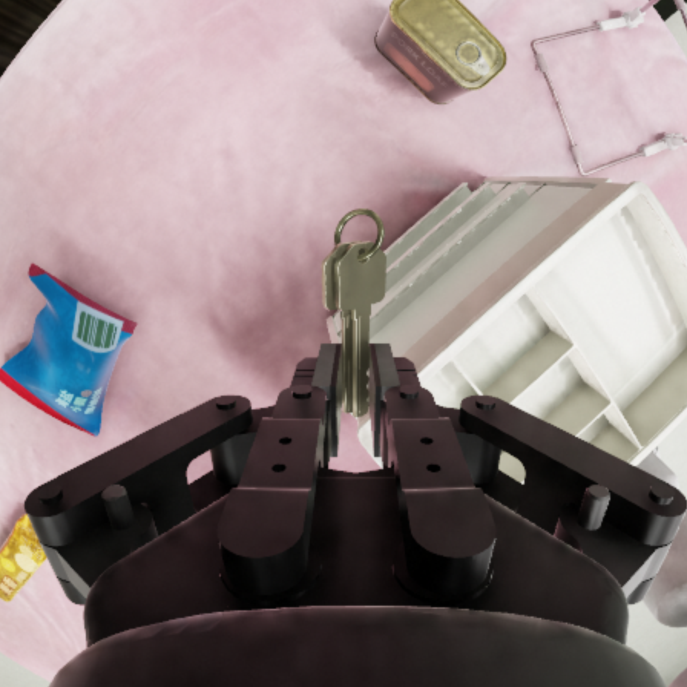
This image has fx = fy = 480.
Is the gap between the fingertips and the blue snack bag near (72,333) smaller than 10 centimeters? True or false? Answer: False
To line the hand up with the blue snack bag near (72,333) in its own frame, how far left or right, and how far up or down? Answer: 25.1 centimeters left, 5.2 centimeters down
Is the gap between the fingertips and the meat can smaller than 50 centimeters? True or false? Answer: True
